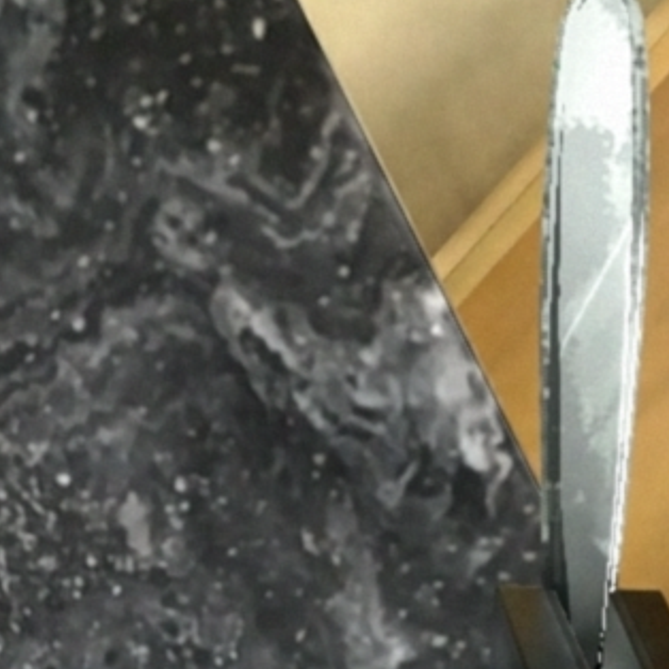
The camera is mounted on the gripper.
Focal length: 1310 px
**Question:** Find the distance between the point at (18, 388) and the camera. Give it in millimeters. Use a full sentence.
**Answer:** In camera coordinates, the point at (18, 388) has a depth of 219 millimeters.

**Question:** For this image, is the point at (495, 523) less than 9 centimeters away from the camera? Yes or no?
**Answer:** No

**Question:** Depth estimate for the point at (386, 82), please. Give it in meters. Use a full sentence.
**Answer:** From the lens, the point at (386, 82) is about 0.358 meters away.

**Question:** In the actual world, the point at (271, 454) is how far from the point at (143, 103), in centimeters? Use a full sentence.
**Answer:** The real-world distance between the point at (271, 454) and the point at (143, 103) is approximately 6.1 centimeters.

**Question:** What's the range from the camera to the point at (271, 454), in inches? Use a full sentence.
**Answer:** The range from the camera to the point at (271, 454) is 8.6 inches.

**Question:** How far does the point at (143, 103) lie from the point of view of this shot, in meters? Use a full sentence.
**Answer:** Along the camera's viewing axis, the point at (143, 103) is 0.211 meters out.

